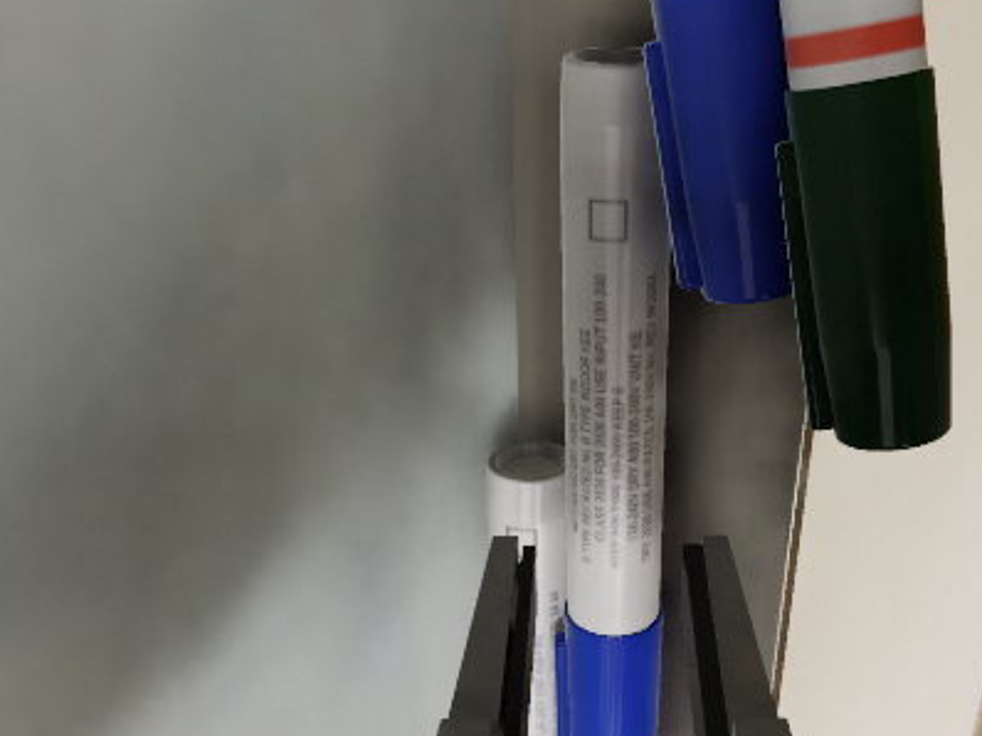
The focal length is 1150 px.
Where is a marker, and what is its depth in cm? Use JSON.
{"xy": [615, 102], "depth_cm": 15.6}
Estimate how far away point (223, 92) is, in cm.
13.5
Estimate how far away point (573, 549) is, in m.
0.195
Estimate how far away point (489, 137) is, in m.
0.181
